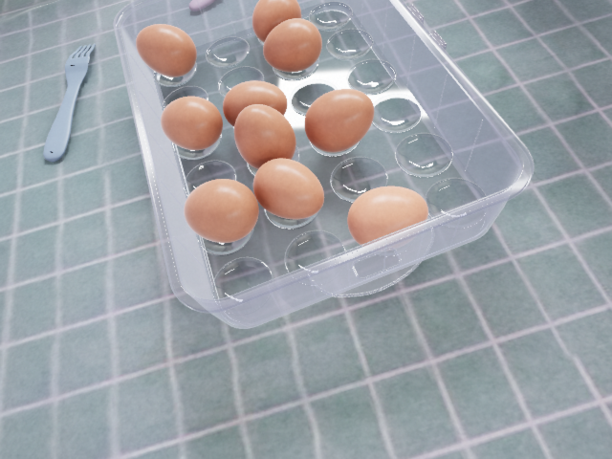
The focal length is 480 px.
Report the depth difference of the blue fork at (54, 142) with respect to the surface at (120, 376). Reply in plain English.
It's 0.116m farther away.

how far the brown egg at (227, 215) from the blue fork at (54, 142)
Reply in plain English.
It's about 0.222m.

Answer this for the image: the surface at (341, 384) closer to the camera than the surface at (140, 281)? (yes/no)
Yes

Compare the depth of the surface at (20, 116) and the brown egg at (227, 215). Which is farther? Reply in plain English.
That's the surface at (20, 116).

Along the camera's optical axis, how much farther is the surface at (446, 30) than the surface at (251, 386)? Reply in plain English.
Depth difference is 0.144m.

Need depth of the surface at (69, 137) from the camera. Reply in plain English.
Somewhere near 0.431m.

How much distance lies between the surface at (69, 137) and the surface at (251, 386), point to point? Reply in plain English.
They're about 0.288m apart.

